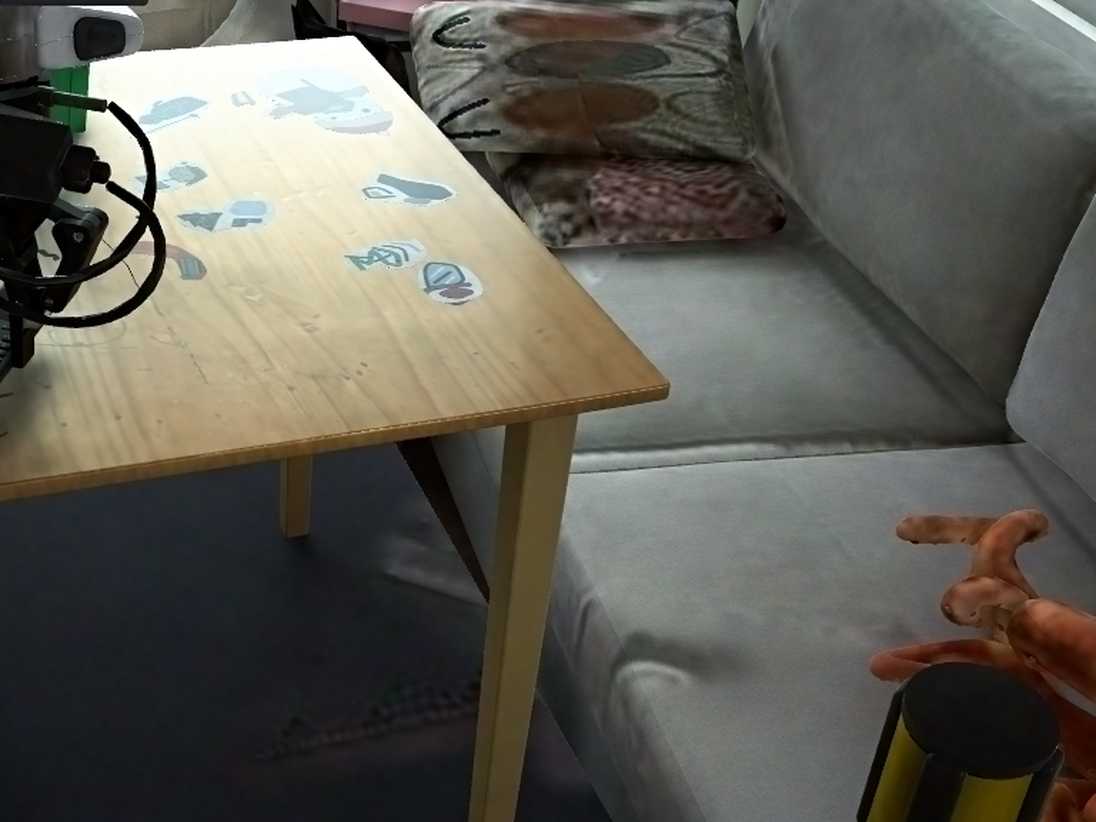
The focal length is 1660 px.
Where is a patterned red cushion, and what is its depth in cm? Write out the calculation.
Location: (707, 197)
Edge pixels: (510, 199), (786, 207)
Size in the image = √((786 - 510)² + (207 - 199)²) = 276 px
True size ≈ 38.0 cm
Depth = focal length × true size / size in the image = 1660 × 38.0 / 276 = 228.6 cm
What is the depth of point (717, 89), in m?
2.367
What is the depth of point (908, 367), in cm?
208.6
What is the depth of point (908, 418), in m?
1.990
